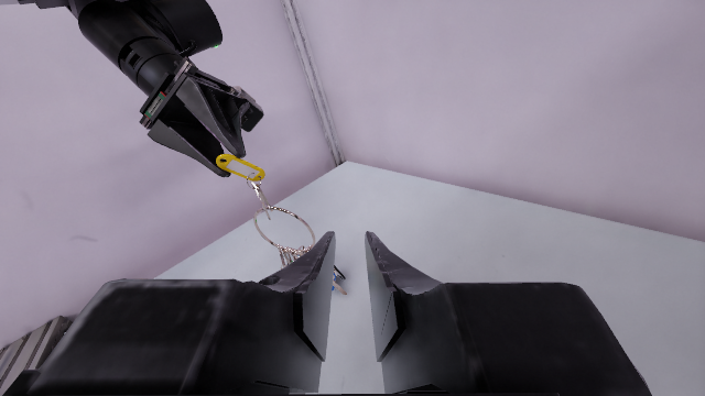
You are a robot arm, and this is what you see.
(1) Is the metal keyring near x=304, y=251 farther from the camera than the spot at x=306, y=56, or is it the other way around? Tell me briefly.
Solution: The spot at x=306, y=56.
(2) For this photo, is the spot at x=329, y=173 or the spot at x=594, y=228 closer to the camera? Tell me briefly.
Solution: The spot at x=594, y=228, by the look of it.
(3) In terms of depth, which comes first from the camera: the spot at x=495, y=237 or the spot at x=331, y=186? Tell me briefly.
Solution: The spot at x=495, y=237.
